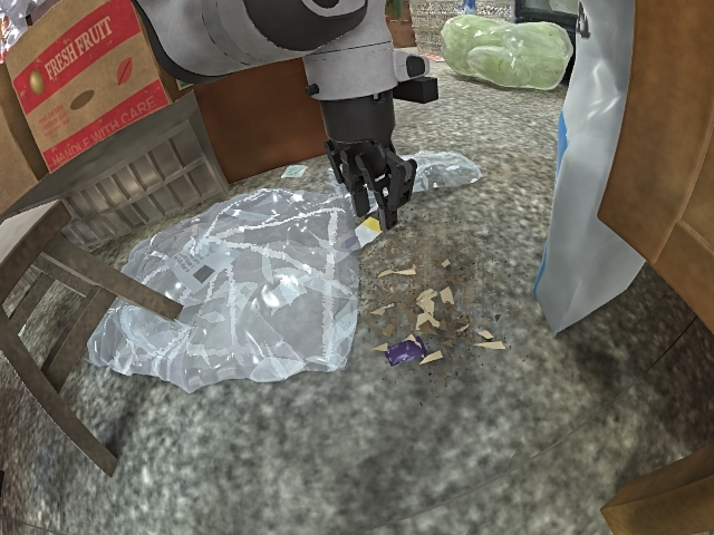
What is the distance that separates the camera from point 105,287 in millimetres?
242

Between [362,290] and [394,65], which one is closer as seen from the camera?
[394,65]

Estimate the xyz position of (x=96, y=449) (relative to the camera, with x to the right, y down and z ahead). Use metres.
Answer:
(-0.262, 0.183, 0.196)

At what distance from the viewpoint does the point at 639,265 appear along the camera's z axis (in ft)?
0.796

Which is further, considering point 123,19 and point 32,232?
point 123,19

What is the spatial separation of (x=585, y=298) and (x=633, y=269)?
8.3 centimetres

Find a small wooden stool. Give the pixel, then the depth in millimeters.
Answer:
(25,237), 140 millimeters

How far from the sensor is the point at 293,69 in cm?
46.9

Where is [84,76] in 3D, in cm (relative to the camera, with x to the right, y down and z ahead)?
(-40.9, -28.7, 27.4)

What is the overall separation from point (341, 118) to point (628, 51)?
25.6cm

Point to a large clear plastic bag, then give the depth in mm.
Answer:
(262,334), 278 mm

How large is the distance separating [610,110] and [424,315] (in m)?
0.247

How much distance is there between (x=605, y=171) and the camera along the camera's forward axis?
15.9 cm

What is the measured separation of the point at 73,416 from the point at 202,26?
348mm

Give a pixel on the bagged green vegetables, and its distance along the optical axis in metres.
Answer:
[514, 44], 0.722 metres

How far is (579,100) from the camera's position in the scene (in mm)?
190

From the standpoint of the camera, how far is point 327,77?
0.237 m

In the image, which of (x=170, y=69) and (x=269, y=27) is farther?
(x=170, y=69)

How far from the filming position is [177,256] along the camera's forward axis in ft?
1.198

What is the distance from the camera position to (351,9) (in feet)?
0.534
